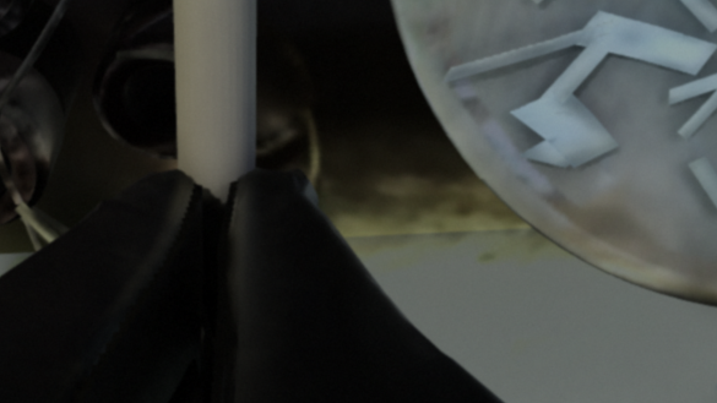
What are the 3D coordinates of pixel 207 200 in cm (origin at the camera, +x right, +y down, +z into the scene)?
(-1.0, 0.0, 7.4)

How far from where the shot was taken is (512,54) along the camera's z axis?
315 mm

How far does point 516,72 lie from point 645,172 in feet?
0.185

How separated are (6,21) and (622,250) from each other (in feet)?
1.385

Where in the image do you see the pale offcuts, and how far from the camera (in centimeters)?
[569, 135], 33.1 centimeters

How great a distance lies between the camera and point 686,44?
0.338 m

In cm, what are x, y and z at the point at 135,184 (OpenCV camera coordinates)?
(-1.5, -0.1, 7.2)

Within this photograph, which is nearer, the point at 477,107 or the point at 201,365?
the point at 201,365

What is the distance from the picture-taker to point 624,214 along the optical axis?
346mm

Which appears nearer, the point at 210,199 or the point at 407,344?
the point at 407,344

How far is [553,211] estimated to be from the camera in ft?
1.097

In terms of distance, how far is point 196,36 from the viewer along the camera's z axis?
6.8cm

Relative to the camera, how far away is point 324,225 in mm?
63

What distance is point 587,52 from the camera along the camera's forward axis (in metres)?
0.328

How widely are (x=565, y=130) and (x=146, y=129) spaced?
46.4cm

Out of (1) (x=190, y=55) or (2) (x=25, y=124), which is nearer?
(1) (x=190, y=55)

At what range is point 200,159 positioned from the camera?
7.2 cm
